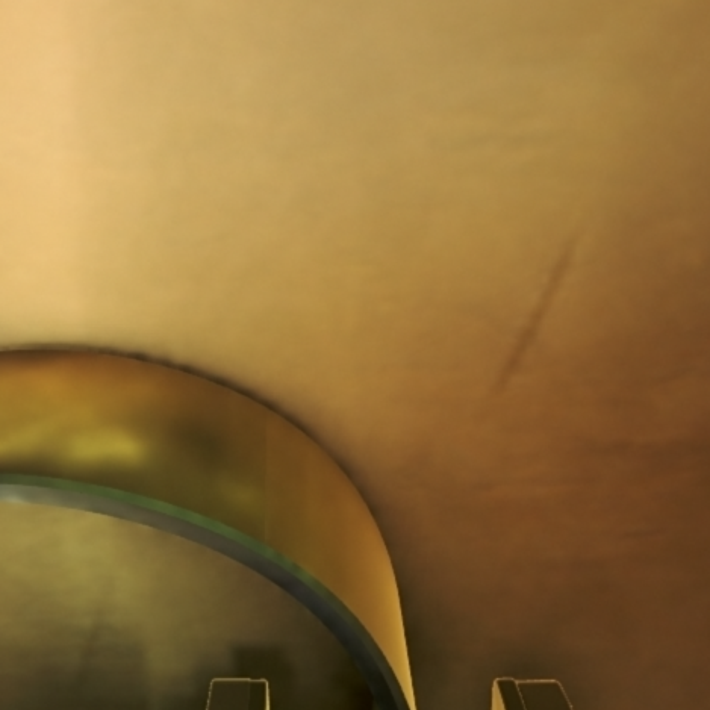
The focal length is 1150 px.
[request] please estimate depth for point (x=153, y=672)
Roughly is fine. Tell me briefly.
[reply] Estimated at 0.15 m.
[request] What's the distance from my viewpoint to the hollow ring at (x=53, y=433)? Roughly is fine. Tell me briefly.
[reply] 0.11 m.
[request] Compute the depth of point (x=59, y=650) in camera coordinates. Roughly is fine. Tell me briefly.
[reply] 0.15 m, roughly.
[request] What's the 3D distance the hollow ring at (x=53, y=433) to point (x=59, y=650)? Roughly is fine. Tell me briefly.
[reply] 0.05 m or so.
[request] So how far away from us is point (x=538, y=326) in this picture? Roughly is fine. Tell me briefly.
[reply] Roughly 0.13 m.
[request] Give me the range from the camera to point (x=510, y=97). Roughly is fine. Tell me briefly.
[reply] Somewhere near 0.12 m.
